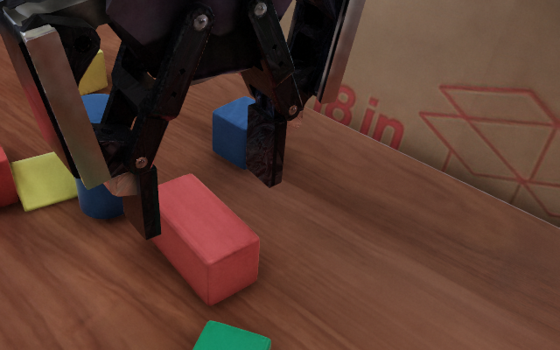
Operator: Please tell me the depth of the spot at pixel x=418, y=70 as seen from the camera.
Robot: about 374 millimeters
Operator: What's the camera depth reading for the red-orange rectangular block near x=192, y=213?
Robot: about 264 millimeters
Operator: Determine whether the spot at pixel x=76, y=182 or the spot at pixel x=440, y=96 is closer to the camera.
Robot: the spot at pixel x=76, y=182
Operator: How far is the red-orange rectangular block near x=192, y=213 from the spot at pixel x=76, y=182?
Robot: about 71 millimeters
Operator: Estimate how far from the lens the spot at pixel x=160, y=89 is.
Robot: about 194 millimeters
